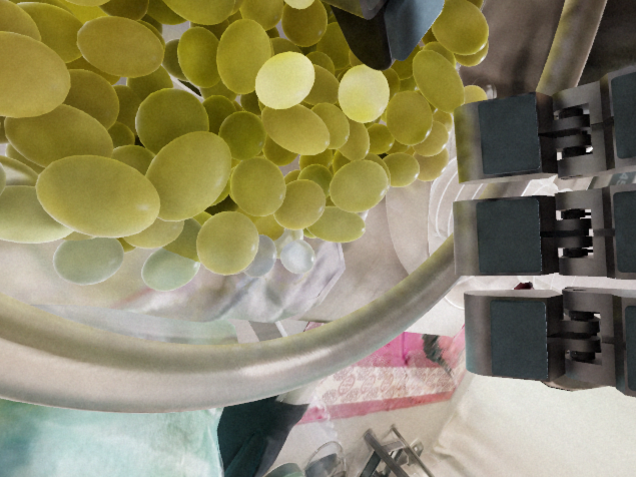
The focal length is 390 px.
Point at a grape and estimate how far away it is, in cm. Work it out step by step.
Position in the image: (4, 80)
Opposite edges: (23, 35), (23, 116)
Apparent size = 116 - 35 = 81 px
Real size: about 1.5 cm
Depth = focal length * real size / apparent size = 390 * 1.5 / 81 = 7.2 cm
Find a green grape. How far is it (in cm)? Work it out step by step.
Position in the image: (363, 81)
Opposite edges: (339, 84), (387, 104)
Apparent size = sqrt((387 - 339)^2 + (104 - 84)^2) = 52 px
Real size: about 1.9 cm
Depth = focal length * real size / apparent size = 390 * 1.9 / 52 = 14.2 cm
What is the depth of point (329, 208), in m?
0.159
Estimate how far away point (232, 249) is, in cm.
11.5
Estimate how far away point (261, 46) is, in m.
0.116
